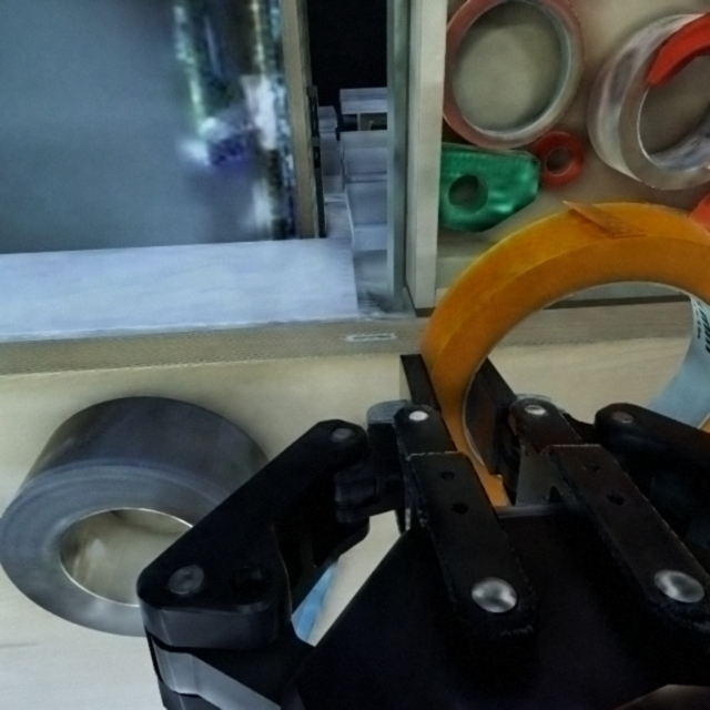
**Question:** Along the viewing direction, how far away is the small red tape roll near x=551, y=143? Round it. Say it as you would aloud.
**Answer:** Thirty-five centimetres

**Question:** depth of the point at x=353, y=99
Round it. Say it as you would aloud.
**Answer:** Seventy-six centimetres

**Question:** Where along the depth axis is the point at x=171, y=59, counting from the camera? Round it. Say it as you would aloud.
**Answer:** Forty centimetres

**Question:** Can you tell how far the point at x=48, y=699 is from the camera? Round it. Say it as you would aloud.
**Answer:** Forty-two centimetres

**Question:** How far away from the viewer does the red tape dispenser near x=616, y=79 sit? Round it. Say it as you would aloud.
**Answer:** Thirty-two centimetres

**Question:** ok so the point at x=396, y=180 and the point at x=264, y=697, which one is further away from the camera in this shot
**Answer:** The point at x=396, y=180

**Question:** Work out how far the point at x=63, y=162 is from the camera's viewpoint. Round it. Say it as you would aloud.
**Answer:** Forty-three centimetres

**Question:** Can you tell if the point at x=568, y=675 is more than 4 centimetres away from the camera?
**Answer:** Yes

